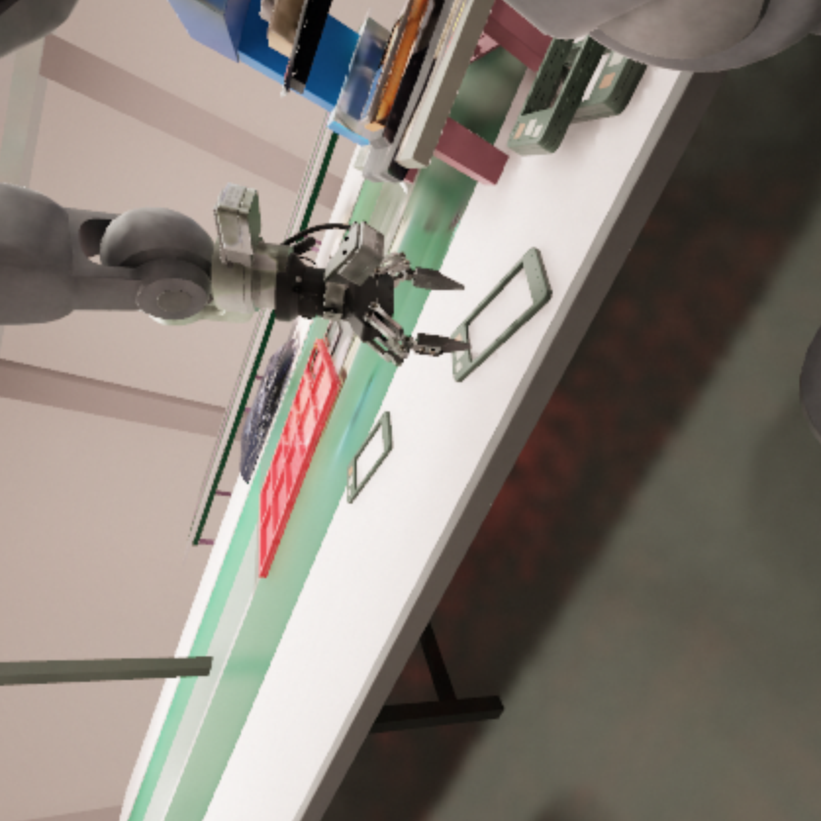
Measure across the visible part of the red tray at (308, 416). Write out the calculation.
Physical span ≈ 58.3 cm
Edges: (258, 552), (329, 357)
Span in the image = √((329 - 258)² + (552 - 357)²) = 208 px
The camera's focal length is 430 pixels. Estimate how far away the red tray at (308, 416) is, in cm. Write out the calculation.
Depth = focal length × physical span / span in the image = 430 × 58.3 / 208 = 120.5 cm
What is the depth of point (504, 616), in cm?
137.9
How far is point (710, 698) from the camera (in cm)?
84.6
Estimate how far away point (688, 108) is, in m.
0.346
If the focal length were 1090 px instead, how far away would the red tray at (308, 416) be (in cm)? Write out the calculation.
Depth = focal length × physical span / span in the image = 1090 × 58.3 / 208 = 305.5 cm
